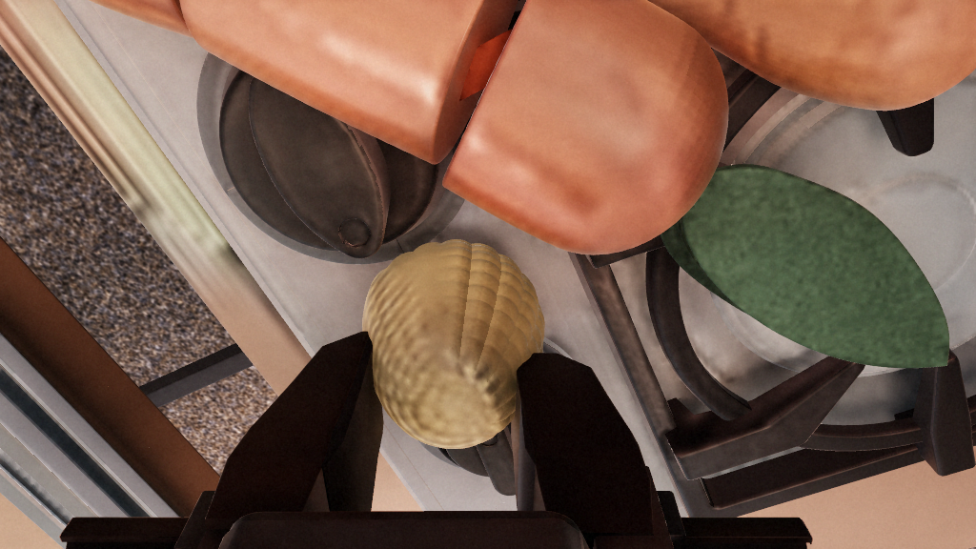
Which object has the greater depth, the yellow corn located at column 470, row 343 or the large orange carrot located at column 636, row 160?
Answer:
the yellow corn
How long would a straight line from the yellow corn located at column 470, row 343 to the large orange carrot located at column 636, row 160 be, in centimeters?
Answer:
~4.1 centimeters
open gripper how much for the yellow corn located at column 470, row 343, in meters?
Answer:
~0.034 meters
